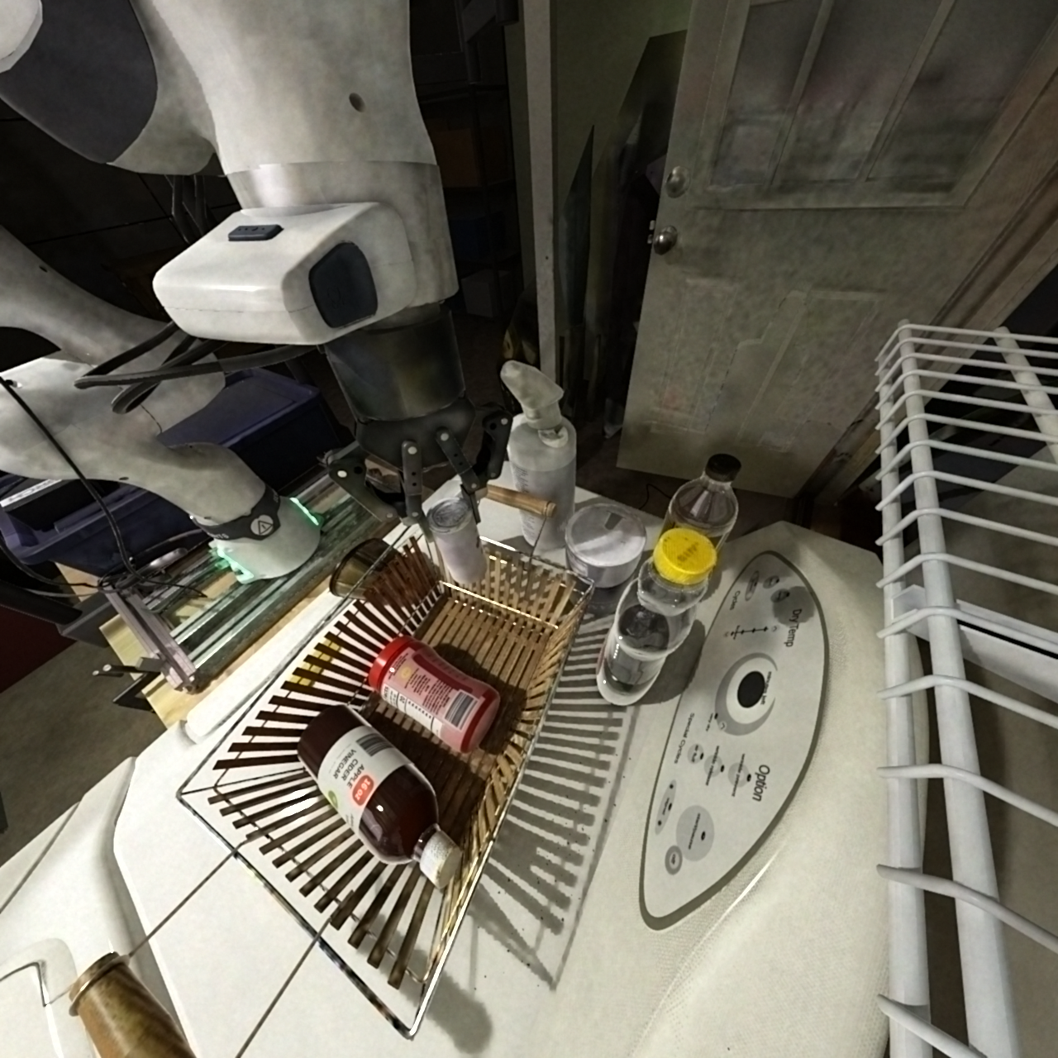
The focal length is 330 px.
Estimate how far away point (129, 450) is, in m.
0.406
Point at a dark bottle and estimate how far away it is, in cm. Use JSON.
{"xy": [364, 799], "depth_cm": 27.3}
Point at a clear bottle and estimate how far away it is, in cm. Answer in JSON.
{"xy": [651, 620], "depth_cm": 24.6}
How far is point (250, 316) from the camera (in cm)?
11.3
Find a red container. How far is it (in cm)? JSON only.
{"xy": [463, 729], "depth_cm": 30.9}
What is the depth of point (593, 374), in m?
2.004
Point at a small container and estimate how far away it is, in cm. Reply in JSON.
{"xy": [452, 543], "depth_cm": 29.3}
